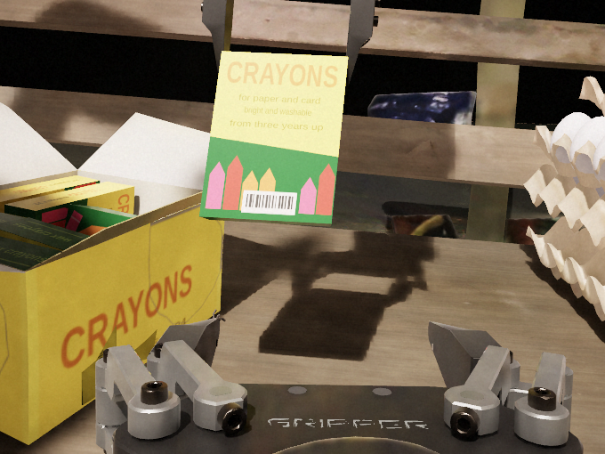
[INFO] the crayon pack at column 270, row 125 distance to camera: 11.7 inches
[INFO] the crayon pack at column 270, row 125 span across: 2.7 inches
